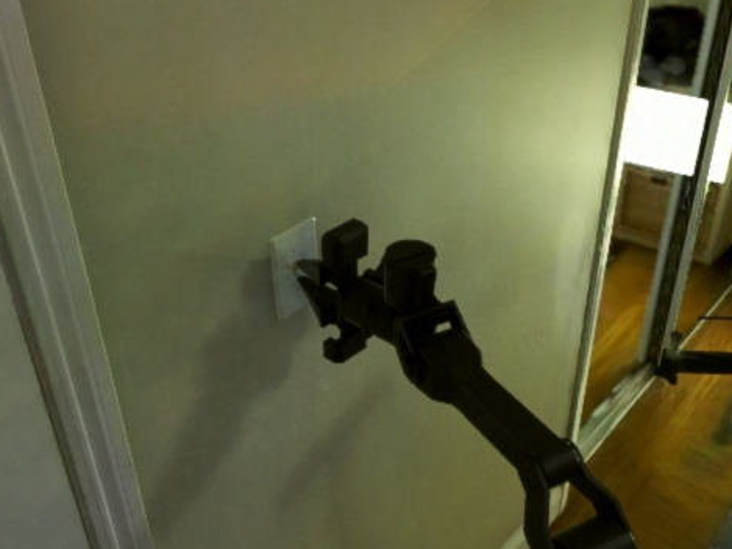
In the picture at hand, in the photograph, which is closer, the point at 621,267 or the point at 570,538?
the point at 570,538

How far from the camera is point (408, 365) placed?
838 mm

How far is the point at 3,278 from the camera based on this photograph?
2.279ft

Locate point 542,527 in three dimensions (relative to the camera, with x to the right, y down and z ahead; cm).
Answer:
(15.2, 21.9, 68.1)

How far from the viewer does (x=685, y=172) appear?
245.4cm

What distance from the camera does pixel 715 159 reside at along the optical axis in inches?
98.17

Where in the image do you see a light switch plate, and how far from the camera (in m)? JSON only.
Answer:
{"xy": [281, 261], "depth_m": 0.989}

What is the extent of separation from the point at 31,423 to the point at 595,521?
1.812ft

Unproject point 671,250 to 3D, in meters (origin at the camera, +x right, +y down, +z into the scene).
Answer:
(1.004, -0.079, 2.620)

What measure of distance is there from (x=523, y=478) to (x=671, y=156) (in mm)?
1819

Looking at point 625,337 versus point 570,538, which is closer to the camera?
point 570,538

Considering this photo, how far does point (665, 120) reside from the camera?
2151mm

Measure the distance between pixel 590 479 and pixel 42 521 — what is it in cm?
57.0

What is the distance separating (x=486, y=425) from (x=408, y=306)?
6.43 inches

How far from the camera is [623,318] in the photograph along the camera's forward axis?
2.45 m

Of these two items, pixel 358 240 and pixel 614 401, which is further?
pixel 614 401

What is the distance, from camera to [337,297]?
93.4 cm

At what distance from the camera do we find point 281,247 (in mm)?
979
